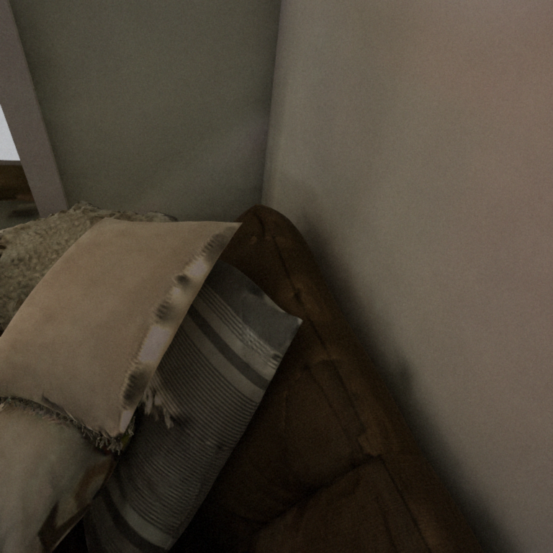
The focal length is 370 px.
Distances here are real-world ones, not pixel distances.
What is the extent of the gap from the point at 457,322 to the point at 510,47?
370mm

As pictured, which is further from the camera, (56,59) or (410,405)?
(56,59)

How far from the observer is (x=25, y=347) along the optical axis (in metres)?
0.652

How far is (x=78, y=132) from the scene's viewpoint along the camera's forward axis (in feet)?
3.697

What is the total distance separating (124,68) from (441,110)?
901mm

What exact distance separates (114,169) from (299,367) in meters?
0.949

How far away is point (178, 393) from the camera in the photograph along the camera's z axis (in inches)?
27.82

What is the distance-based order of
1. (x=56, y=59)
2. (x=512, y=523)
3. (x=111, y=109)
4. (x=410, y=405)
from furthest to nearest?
(x=111, y=109), (x=56, y=59), (x=410, y=405), (x=512, y=523)

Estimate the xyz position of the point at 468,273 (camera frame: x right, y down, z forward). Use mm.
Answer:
(283, -4, 550)

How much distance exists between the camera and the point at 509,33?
445mm

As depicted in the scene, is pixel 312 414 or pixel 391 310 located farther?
pixel 391 310

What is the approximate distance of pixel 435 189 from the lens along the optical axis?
23.19 inches

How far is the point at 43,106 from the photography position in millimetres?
1057

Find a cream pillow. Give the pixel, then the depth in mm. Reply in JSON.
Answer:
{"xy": [106, 330], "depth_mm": 599}

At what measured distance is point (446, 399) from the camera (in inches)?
24.67

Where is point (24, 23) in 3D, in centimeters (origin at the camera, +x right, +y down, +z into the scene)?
(-62.7, -63.0, 92.9)

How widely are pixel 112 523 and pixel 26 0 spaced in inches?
46.71

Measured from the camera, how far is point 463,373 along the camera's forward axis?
0.584 metres
